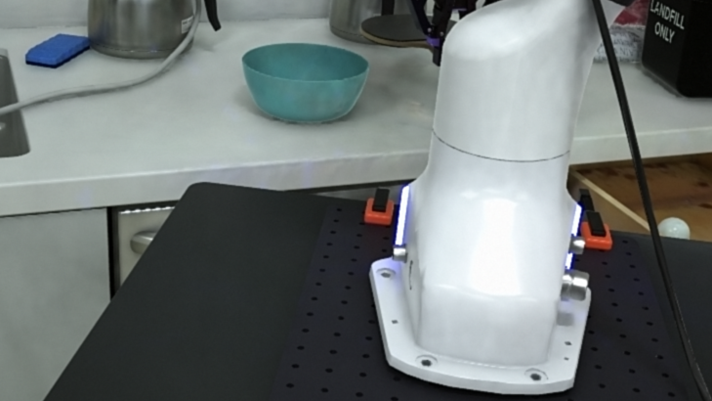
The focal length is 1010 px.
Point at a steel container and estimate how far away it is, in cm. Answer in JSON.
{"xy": [146, 3], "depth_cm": 149.3}
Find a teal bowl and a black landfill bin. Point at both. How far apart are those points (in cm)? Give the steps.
Teal bowl: pixel (282, 72), depth ≈ 141.8 cm
Black landfill bin: pixel (711, 6), depth ≈ 142.4 cm
Difference in the image plane ≈ 61.3 cm
Depth difference = 142.4 − 141.8 = 0.6 cm
Straight-line distance = √(difference in the image plane² + depth difference²) = √(61.3² + 0.6²) = 61.3 cm
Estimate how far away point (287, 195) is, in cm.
106.8
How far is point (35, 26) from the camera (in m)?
1.653
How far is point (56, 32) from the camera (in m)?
1.634
